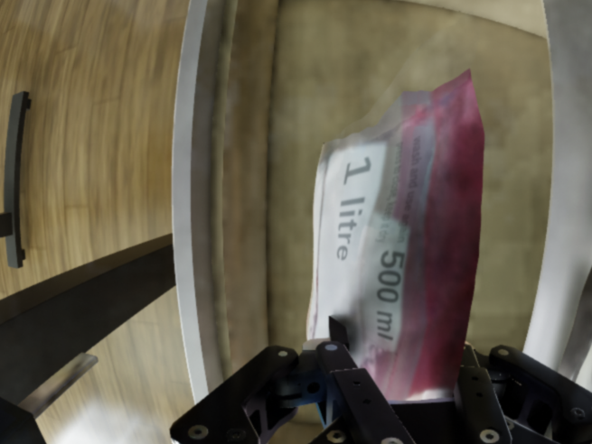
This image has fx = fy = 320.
Q: Tell me if the surface at [344, 276] is nearer to the camera than 30 centimetres. Reply YES or NO.
A: YES
Q: The surface at [468, 402] vs the plastic bag at [412, 136], which is nearer the lens?
A: the surface at [468, 402]
Q: Compute the depth of the surface at [263, 68] in camera coordinates. Give it in cm. No need to be exact. Spell it out.
A: thirty-three centimetres
Q: If you measured straight from the plastic bag at [412, 136] to the surface at [468, 402] with a ruler, what would you get, in cm? No need to be exact. Spell it out.
A: nine centimetres
Q: Can you tell how far the surface at [577, 167] is from the camera, in cm? No need to be exact. Spell it out.
A: thirteen centimetres
